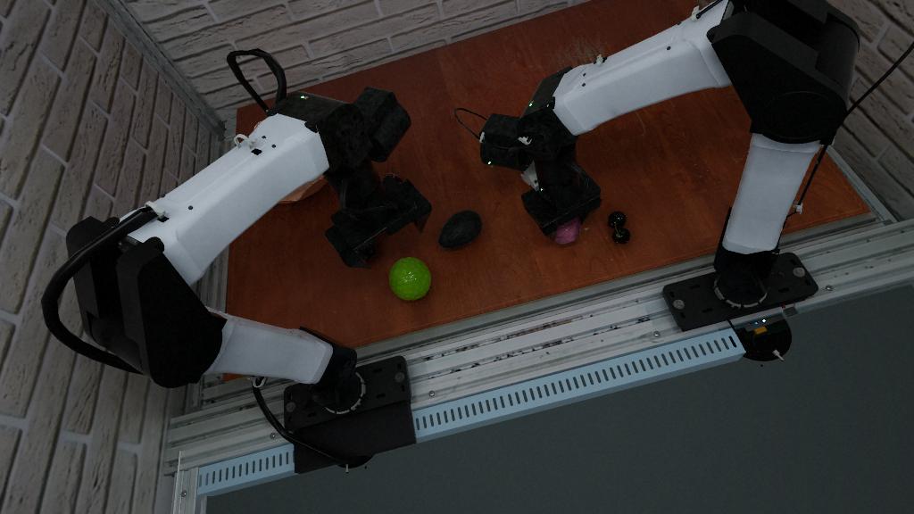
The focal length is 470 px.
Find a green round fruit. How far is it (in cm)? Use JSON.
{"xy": [412, 282], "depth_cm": 76.5}
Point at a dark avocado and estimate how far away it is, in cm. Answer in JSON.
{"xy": [469, 224], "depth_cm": 81.0}
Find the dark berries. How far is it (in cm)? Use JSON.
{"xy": [617, 218], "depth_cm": 79.0}
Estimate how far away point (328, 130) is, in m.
0.465
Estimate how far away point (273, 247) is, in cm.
93.7
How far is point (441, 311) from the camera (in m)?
0.799
